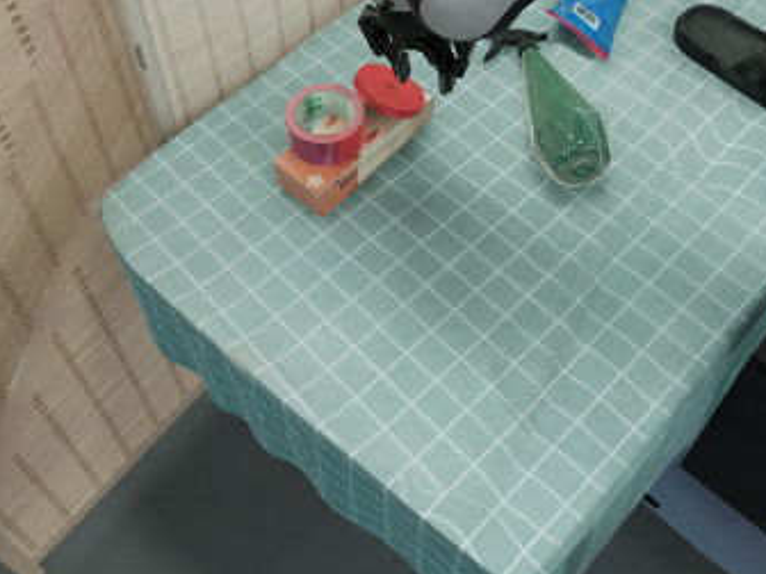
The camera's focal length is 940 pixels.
(1) will need to grip the red tape roll, how wide is it
Give it in cm. Answer in JSON.
Solution: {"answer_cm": 9.6}
(2) will need to grip the green spray bottle at [557, 110], how wide is it
Give it in cm. Answer in JSON.
Solution: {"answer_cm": 8.9}
(3) Where along the depth axis is the red round lid, counting from the camera in cm? Answer in JSON.
Solution: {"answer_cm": 120.2}
(4) The red tape roll at [324, 144] from the red round lid at [384, 92], distance in cm? Answer in JSON.
Solution: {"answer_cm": 11.1}
